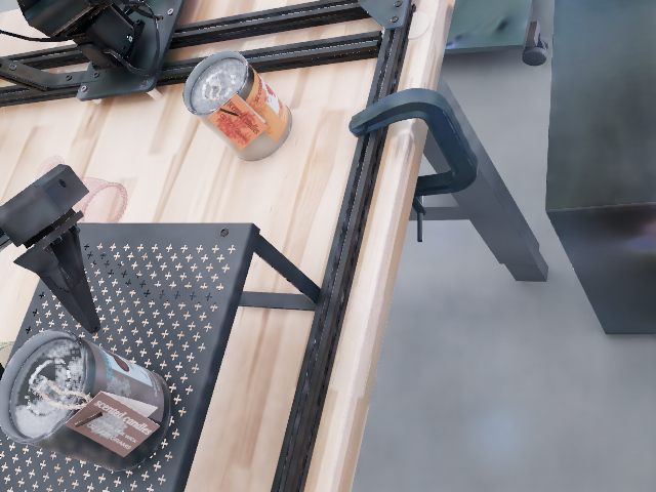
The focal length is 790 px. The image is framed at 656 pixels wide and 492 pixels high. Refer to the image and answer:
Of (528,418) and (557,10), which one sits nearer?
(557,10)

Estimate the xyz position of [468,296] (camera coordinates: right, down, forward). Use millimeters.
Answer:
(281, 101, 1577)

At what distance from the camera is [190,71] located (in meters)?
0.930

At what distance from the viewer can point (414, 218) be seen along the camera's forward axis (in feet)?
4.521

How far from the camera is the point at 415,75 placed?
0.790 m

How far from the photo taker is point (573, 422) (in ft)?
4.514

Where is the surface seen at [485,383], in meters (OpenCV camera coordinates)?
(0.295, 0.258, 1.481)

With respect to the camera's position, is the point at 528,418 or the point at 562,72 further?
the point at 528,418

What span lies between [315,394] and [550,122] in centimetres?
60.9

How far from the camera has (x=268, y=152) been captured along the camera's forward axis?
83.0cm

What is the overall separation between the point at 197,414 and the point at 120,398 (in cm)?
7.4

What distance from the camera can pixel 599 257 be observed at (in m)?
1.133

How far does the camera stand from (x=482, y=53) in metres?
1.838

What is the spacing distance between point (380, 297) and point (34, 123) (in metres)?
0.610

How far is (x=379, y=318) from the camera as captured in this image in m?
0.712

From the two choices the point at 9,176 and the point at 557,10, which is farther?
the point at 557,10

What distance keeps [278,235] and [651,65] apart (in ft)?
1.968
